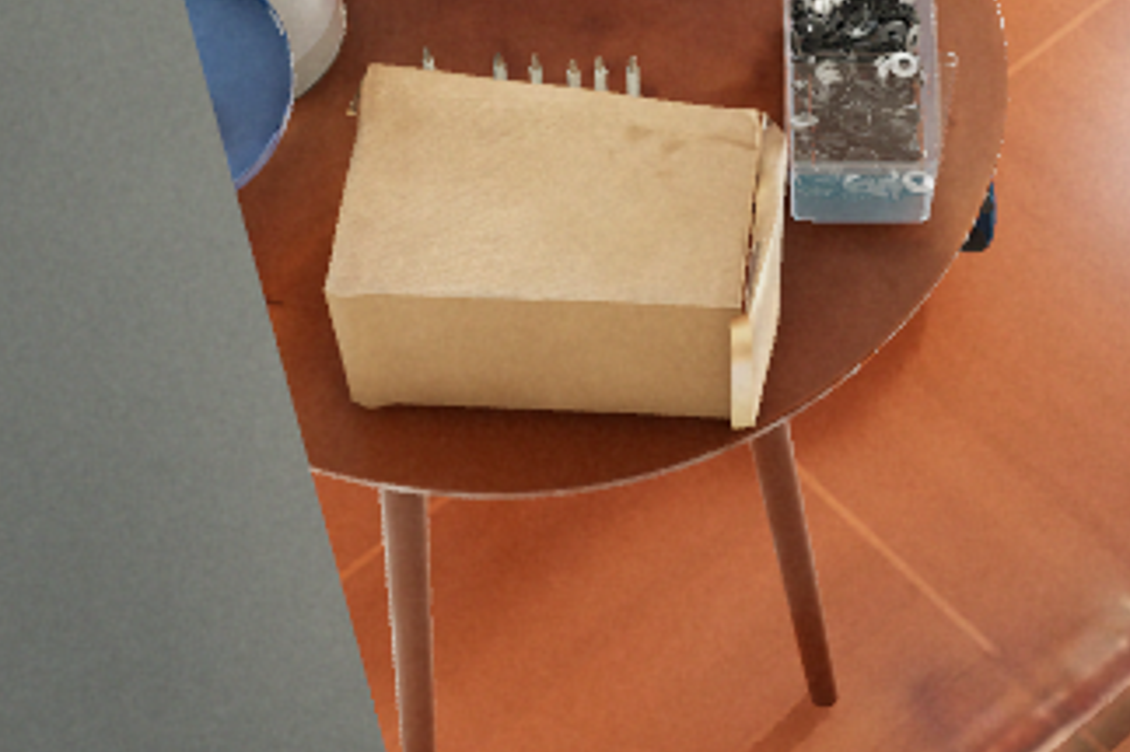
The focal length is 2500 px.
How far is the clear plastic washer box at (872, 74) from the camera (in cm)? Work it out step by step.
Actual size ≈ 7.6 cm
Opposite edges: (784, 76), (954, 73)
Apparent size = √((954 - 784)² + (76 - 73)²) = 170 px
Distance = focal length · actual size / apparent size = 2500 · 7.6 / 170 = 111.8 cm
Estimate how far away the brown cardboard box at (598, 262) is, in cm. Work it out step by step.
Actual size ≈ 21.9 cm
Opposite edges: (336, 230), (779, 285)
Apparent size = √((779 - 336)² + (285 - 230)²) = 446 px
Distance = focal length · actual size / apparent size = 2500 · 21.9 / 446 = 122.8 cm
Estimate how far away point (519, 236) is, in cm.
123.1
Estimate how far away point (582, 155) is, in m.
1.257
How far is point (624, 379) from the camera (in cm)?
125.5
